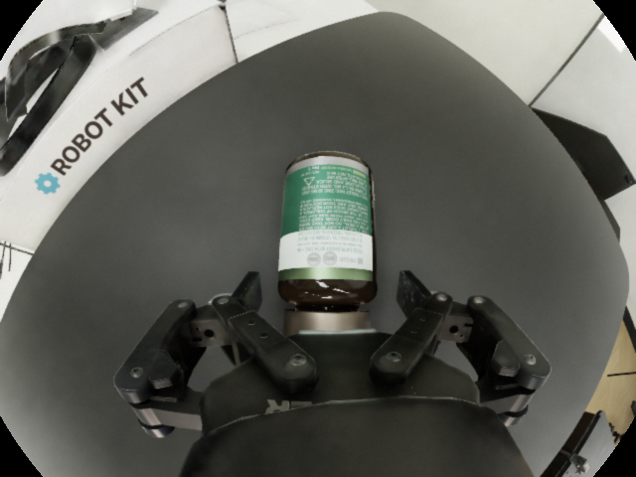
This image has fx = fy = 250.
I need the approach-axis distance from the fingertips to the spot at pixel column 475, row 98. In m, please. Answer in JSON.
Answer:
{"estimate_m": 0.141}
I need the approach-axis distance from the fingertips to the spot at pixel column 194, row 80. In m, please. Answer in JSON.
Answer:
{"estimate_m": 0.146}
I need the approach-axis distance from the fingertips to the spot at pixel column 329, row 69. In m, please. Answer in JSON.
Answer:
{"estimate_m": 0.147}
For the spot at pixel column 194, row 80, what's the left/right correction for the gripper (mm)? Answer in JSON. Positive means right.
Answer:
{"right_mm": -168}
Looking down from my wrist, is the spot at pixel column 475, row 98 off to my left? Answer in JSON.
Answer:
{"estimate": false}
